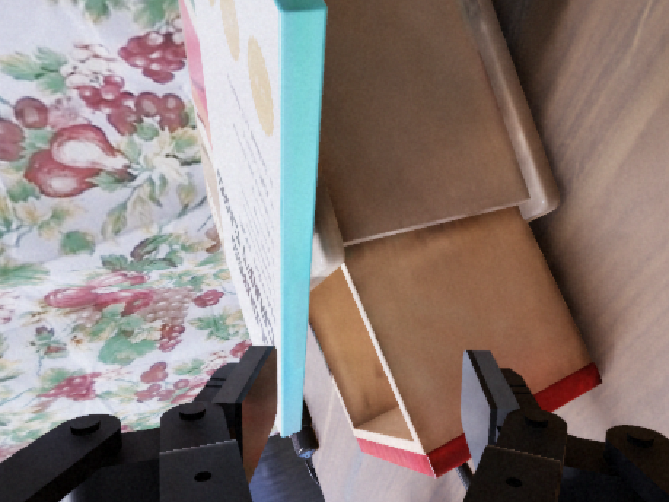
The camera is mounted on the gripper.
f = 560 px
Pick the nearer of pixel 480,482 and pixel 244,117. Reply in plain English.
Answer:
From the camera's viewpoint, the closer of pixel 480,482 and pixel 244,117 is pixel 480,482.
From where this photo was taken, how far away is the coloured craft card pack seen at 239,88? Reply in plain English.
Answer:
The estimated depth of the coloured craft card pack seen at 239,88 from the camera is 0.216 m.
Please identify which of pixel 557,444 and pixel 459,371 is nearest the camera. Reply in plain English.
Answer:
Pixel 557,444 and pixel 459,371 differ in depth, and the closer of them is pixel 557,444.
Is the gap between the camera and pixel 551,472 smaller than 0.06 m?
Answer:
Nope.
